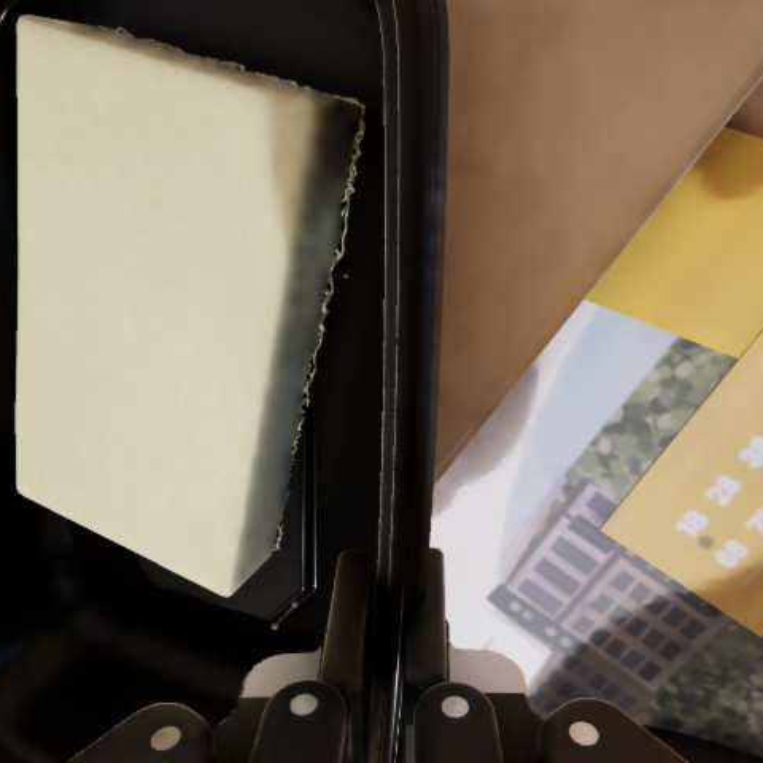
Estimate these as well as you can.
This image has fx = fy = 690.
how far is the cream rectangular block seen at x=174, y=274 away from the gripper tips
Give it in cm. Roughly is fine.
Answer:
8 centimeters
